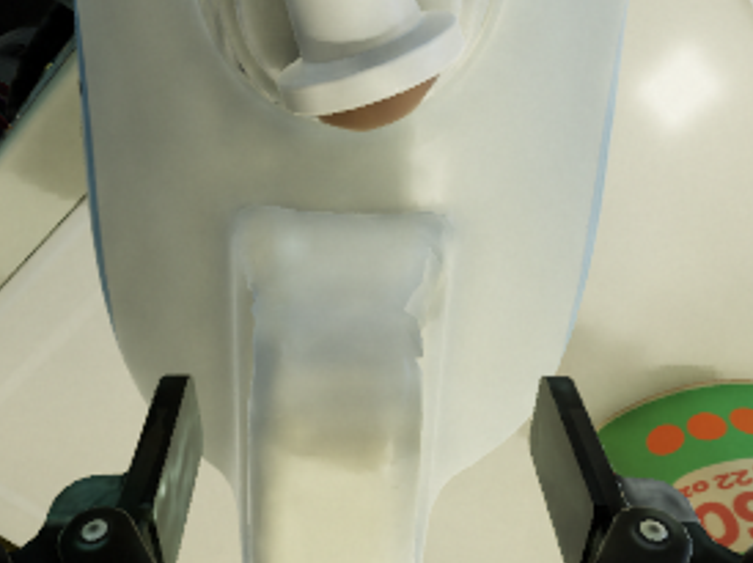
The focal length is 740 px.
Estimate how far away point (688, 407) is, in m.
0.443
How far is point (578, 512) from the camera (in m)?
0.131
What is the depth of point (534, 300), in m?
0.214
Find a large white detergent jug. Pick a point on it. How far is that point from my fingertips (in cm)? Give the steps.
Where the fingertips would meet: pixel (365, 382), depth: about 16.8 cm
Large white detergent jug: pixel (300, 174), depth: about 17.6 cm
Forward = object depth - fingertip depth = 17.6 - 16.8 = 0.8 cm
Right of the fingertips: about -1.5 cm
Down from the fingertips: about -4.9 cm
Total distance = sqrt(forward^2 + right^2 + down^2) = sqrt(0.8^2 + (-1.5)^2 + (-4.9)^2) = 5.2 cm
